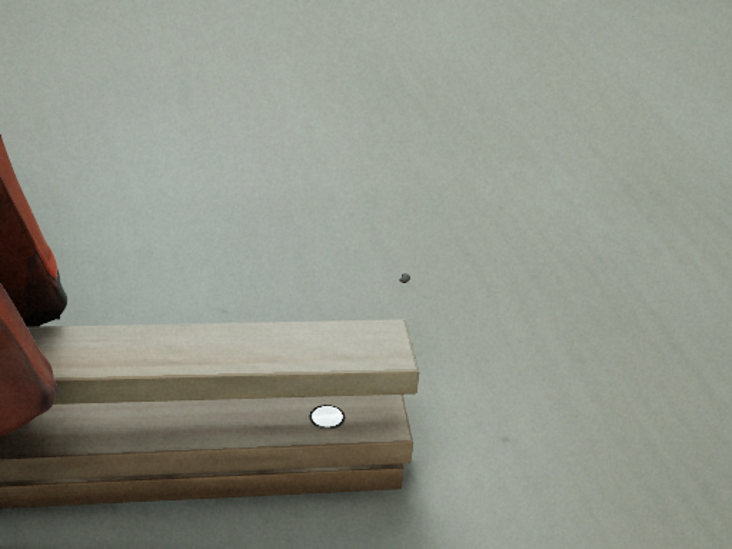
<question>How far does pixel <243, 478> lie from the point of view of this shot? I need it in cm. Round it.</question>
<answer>24</answer>
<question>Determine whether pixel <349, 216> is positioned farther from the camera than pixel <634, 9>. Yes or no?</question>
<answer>No</answer>
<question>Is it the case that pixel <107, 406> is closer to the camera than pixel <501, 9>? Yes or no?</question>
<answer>Yes</answer>
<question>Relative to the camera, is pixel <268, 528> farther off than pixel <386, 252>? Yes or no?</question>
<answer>No</answer>
